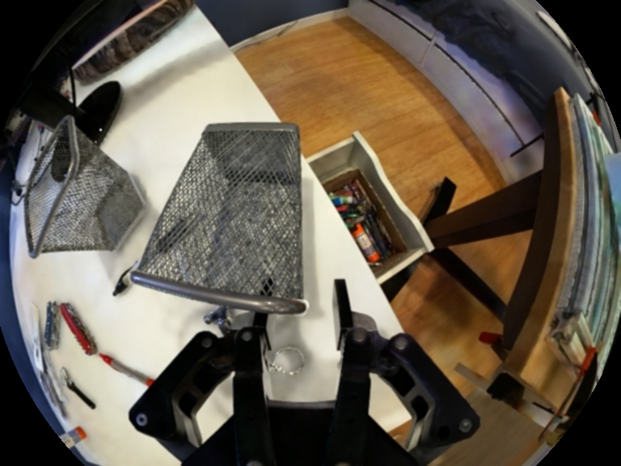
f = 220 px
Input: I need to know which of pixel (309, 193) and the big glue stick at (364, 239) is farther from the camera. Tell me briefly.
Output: My answer is the big glue stick at (364, 239).
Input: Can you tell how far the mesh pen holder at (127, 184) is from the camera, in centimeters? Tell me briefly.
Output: 16.7 cm, roughly.
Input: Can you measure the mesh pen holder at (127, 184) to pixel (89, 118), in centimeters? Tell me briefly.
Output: Close to 21.4 cm.
